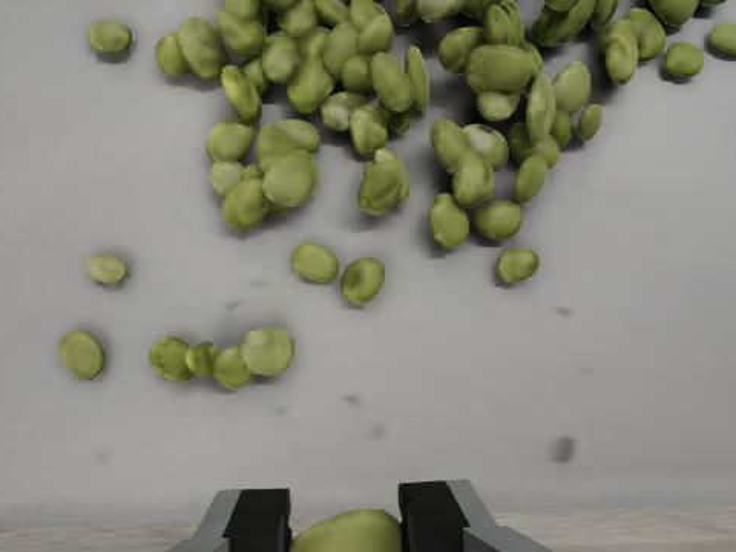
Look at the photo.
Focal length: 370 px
Estimate how far from the lens the broad bean at [95, 32] is.
Answer:
6.1 inches
Next, the distance between point [534, 381] and the broad bean at [95, 32].
Answer:
9.9 inches
distance camera point [250, 20]
Answer:
6.1 inches
Looking at this photo, what's the depth of point [131, 28]?
Answer:
6.5 inches
what depth is point [488, 112] at
Answer:
6.3 inches
the depth at point [534, 381]?
Answer:
7.0 inches
